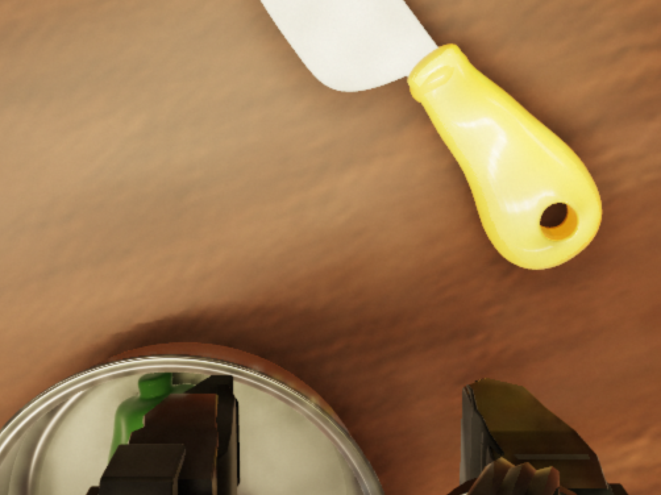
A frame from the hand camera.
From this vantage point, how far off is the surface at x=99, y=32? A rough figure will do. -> 0.21 meters
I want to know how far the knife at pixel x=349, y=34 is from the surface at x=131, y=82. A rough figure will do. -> 0.05 meters
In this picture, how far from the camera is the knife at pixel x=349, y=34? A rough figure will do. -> 0.21 meters
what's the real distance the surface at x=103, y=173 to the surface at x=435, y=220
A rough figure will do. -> 0.08 meters
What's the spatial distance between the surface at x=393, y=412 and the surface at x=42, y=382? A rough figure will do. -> 0.09 meters
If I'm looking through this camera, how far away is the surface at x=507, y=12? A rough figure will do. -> 0.21 meters
